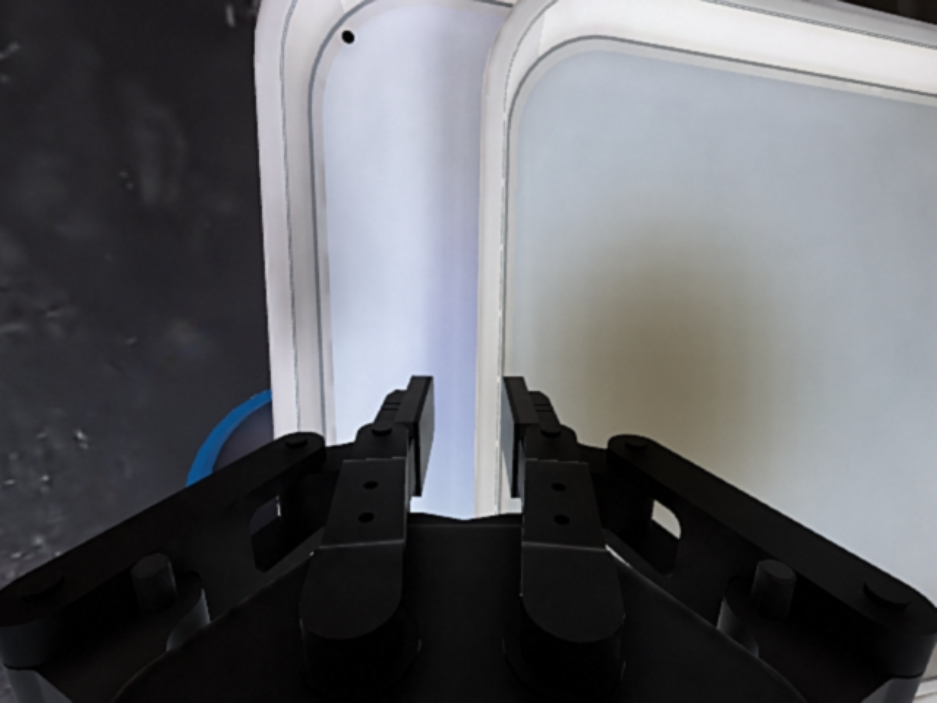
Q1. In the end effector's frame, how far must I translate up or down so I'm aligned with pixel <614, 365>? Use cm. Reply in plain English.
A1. In the gripper's own frame, the vertical correction needed to align with pixel <614, 365> is 1.1 cm down.

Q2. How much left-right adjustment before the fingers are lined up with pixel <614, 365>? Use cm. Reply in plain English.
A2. Roughly 7.0 cm right.

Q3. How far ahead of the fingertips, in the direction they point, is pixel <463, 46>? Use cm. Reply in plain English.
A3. 9.5 cm from the fingertips.

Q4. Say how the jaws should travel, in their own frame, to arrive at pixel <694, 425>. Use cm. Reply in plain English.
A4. 11.5 cm right, 4.5 cm down and 8.1 cm forward in the gripper frame.

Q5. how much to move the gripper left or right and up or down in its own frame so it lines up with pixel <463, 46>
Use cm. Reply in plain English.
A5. To center pixel <463, 46> on the tool axis, the gripper moves 0.2 cm left and 12.7 cm up.

